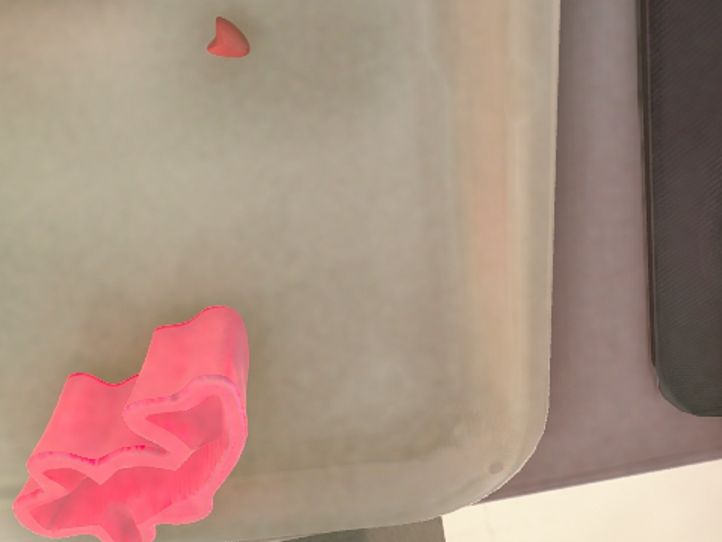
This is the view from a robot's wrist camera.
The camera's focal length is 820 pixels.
Of the surface at 627,62 and the surface at 476,77, the one the claw is nearest to is the surface at 476,77.
Measured left/right from the fingertips, the pink mould at 154,418 sits 3.7 centimeters to the left.
